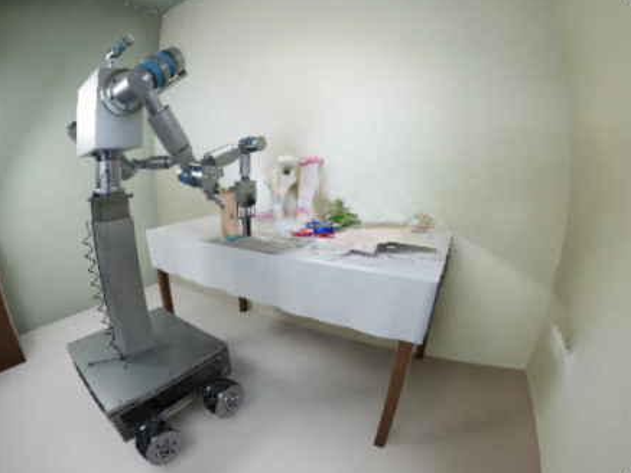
The pink bouquet wrap located at (311, 183) is how far from the camera?
Estimated at 1434 mm.
distance camera the cream wrapped bouquet located at (288, 172)
Its depth is about 1521 mm.
The spot at pixel (75, 100) or the beige wrapping sheet located at (387, 234), which one's closer?
The beige wrapping sheet located at (387, 234) is nearer the lens.
what is distance of the spot at pixel (364, 289) to the camera
Approximately 789 mm.
Depth-wise, which is further back, the spot at pixel (272, 317) or the spot at pixel (71, 426)?
The spot at pixel (272, 317) sits farther back.
Let me check the distance from the pink bouquet wrap located at (311, 183) to the cream wrapped bouquet located at (288, 172).
~175 mm
